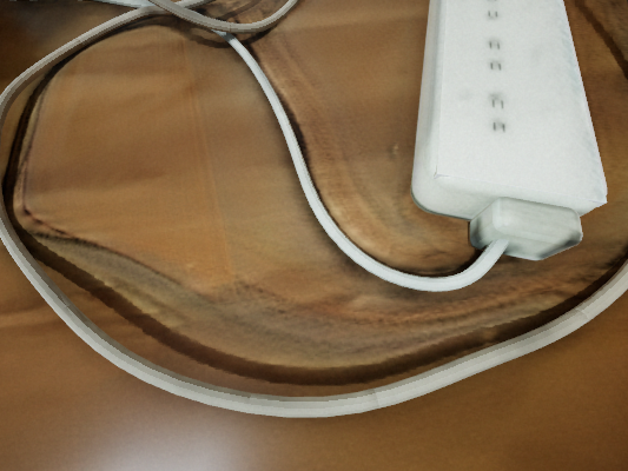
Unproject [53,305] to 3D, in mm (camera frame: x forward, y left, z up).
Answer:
(100, 100, -27)

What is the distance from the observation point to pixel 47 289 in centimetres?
10.4

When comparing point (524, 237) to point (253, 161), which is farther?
point (253, 161)

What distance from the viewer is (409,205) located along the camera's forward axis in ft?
0.467

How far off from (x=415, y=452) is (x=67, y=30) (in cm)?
33.7

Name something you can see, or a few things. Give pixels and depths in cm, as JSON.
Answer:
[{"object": "white power strip", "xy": [521, 159], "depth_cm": 11.9}]

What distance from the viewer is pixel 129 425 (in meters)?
0.100

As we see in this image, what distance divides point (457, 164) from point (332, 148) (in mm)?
65

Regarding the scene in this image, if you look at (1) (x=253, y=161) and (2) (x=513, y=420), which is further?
(1) (x=253, y=161)

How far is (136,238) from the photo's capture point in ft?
0.430

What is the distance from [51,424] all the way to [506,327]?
7.20 inches

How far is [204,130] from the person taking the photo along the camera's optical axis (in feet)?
0.526

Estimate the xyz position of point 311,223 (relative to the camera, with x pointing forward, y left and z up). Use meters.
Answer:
(0.137, 0.002, 0.006)

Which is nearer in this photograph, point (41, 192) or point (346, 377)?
point (346, 377)

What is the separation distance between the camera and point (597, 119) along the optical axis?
0.168 meters

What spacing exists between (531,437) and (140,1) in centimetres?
33.9

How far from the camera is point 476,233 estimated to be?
12.4 centimetres

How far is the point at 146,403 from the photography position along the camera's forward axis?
0.339ft
